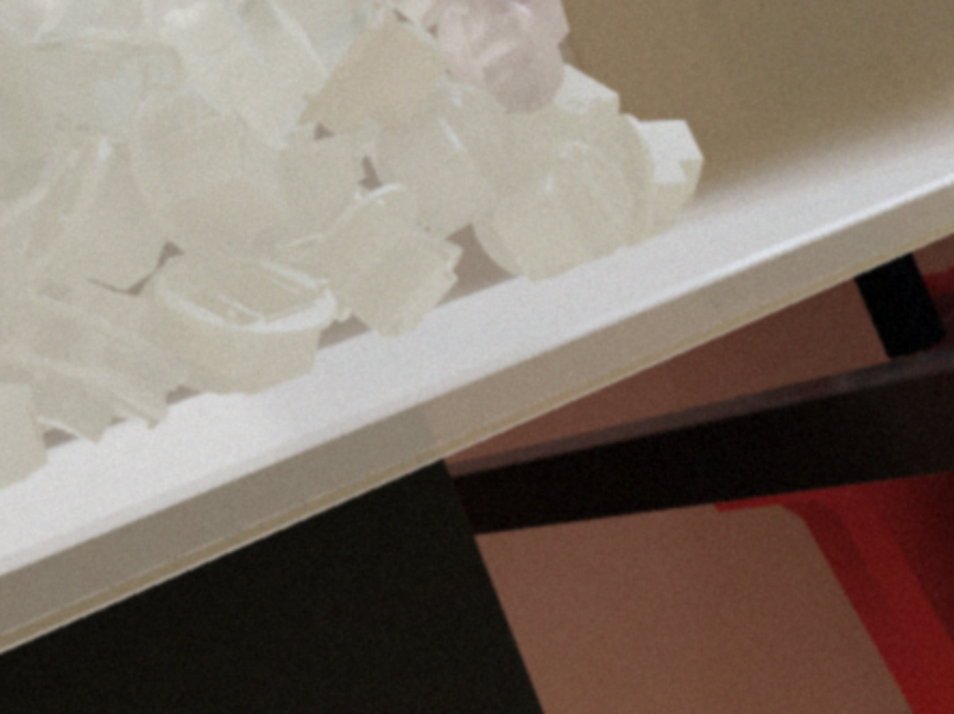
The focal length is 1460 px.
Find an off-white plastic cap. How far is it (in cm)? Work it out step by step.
Pixel: (219, 335)
Edge pixels: (154, 293), (316, 347)
Apparent size = √((316 - 154)² + (347 - 293)²) = 171 px
Real size ≈ 2.9 cm
Distance = focal length · real size / apparent size = 1460 · 2.9 / 171 = 24.8 cm
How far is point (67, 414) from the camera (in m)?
0.24
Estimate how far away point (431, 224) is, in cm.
29.4
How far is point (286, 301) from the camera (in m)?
0.26
